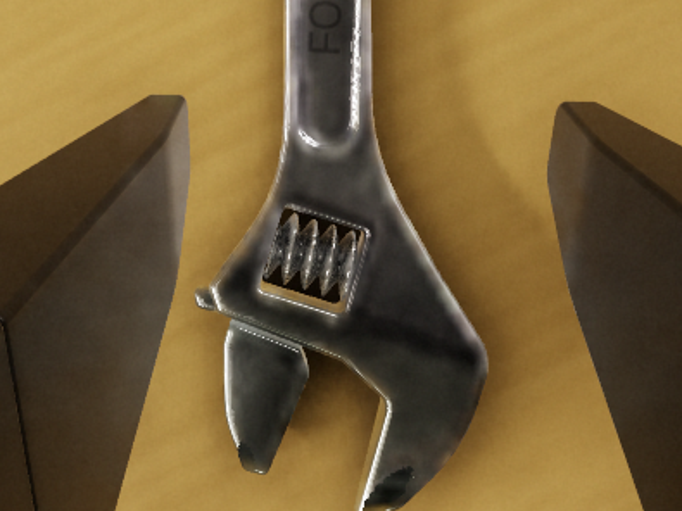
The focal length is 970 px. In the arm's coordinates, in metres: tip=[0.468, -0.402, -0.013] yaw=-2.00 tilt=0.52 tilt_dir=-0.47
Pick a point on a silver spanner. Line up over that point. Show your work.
Silver spanner: at (396, 285)
Going straight down, the gripper lands at: (351, 142)
Gap right in the image ~ 0.006 m
Gap up in the image ~ -0.020 m
Image right, in the arm's axes = (cos(yaw), sin(yaw)) = (cos(-2.00), sin(-2.00)) = (-0.416, -0.909)
Image up, in the arm's axes = (-sin(yaw), cos(yaw)) = (0.909, -0.416)
Move = gap right * image right + gap up * image up = 0.006 * (-0.416, -0.909) + (-0.020) * (0.909, -0.416) = (-0.021, 0.003) m
Target = tip + move = (0.468, -0.402) + (-0.021, 0.003) = (0.447, -0.399) m
Distance to move = sqrt((-0.021)**2 + 0.003**2) = 0.021 m
Lined up before moving (within 0.02 m)? 0.021 >= 0.02, so no
